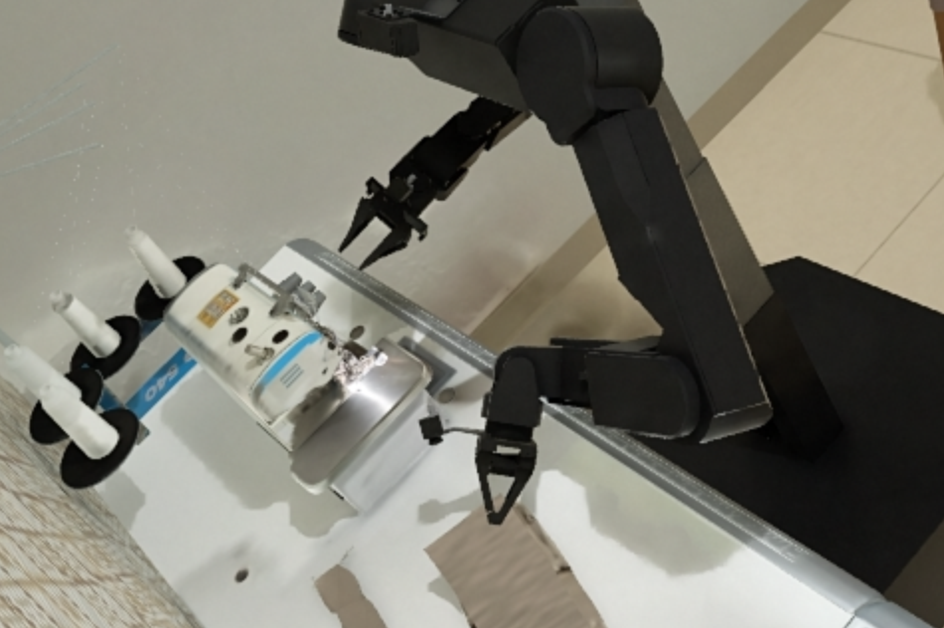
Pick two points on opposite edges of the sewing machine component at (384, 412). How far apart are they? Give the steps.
Actual span: about 19.7 cm
Edge pixels: (331, 485), (423, 361)
Apparent span = sqrt((423 - 331)^2 + (485 - 361)^2) = 154 px
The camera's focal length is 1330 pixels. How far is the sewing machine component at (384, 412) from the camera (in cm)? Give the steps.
Depth = focal length * actual span / apparent span = 1330 * 19.7 / 154 = 170.1 cm
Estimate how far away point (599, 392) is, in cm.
139.3
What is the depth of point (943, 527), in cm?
197.0
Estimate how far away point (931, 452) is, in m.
2.044
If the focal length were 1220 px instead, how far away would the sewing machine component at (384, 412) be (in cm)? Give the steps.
Depth = focal length * actual span / apparent span = 1220 * 19.7 / 154 = 156.1 cm
